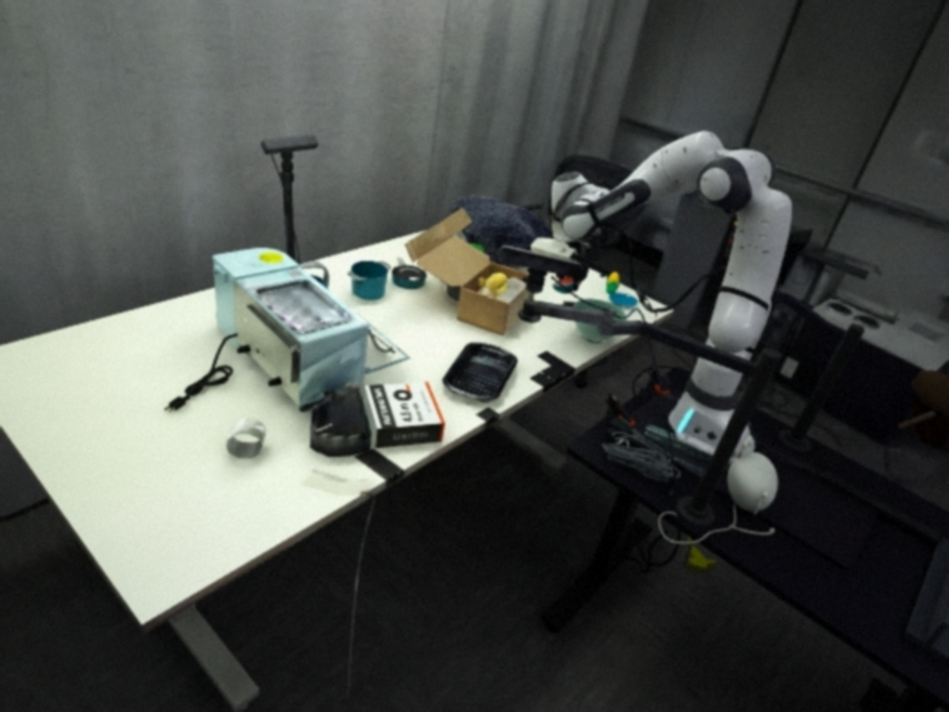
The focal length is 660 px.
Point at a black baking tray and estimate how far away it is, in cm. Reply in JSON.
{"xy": [476, 361], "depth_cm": 182.3}
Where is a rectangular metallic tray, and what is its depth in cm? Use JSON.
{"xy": [297, 306], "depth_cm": 154.2}
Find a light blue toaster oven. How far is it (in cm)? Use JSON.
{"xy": [292, 355], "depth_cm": 142.9}
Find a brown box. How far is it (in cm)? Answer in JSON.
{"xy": [450, 261], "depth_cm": 202.0}
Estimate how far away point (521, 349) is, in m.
1.915
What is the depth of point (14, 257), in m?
1.727
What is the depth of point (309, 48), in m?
2.076
